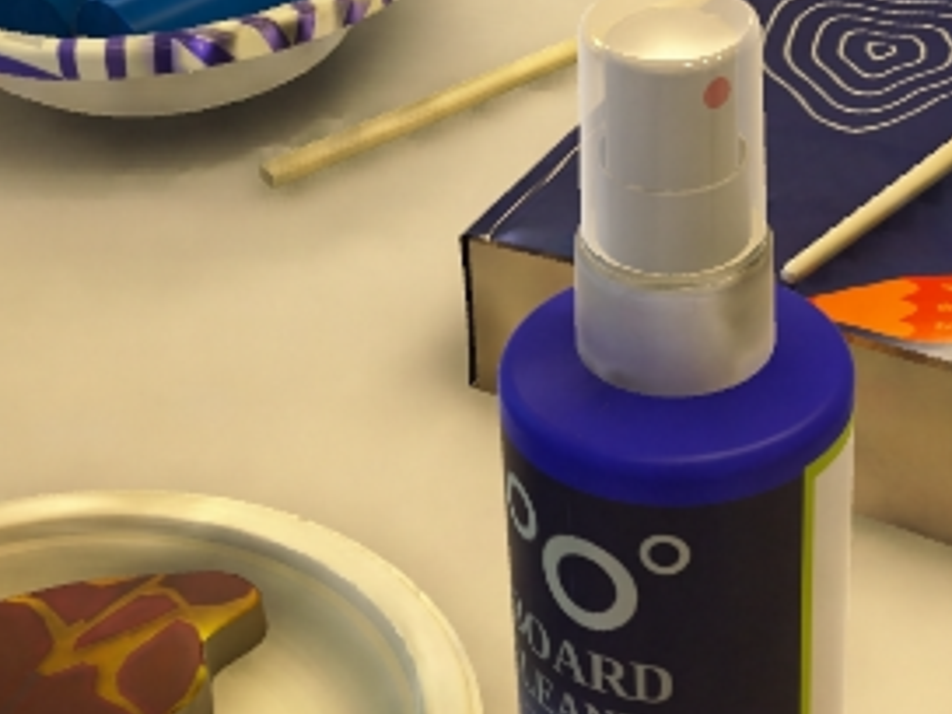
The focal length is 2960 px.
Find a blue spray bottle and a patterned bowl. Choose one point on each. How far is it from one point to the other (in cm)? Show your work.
Blue spray bottle: pixel (740, 421), depth ≈ 40.4 cm
Patterned bowl: pixel (57, 64), depth ≈ 68.2 cm
Gap across the image ≈ 19.2 cm
Depth gap = 68.2 - 40.4 = 27.8 cm
Distance = √(gap across the image² + depth gap²) = √(19.2² + 27.8²) = 33.8 cm
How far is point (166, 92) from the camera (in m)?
0.710
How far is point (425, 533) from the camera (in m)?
0.608
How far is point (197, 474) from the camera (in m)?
0.623
